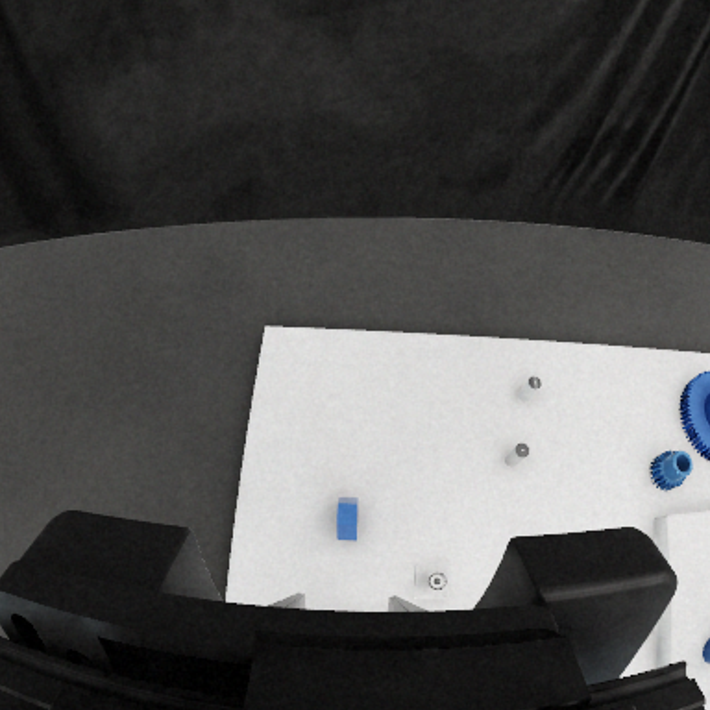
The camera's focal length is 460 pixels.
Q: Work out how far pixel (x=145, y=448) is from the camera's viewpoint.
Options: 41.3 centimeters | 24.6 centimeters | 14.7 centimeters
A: 24.6 centimeters
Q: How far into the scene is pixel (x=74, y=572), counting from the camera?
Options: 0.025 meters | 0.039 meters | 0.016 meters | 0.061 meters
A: 0.039 meters
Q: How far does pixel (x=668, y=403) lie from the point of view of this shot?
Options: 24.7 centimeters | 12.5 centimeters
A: 24.7 centimeters
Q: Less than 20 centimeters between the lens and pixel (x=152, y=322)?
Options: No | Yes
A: No
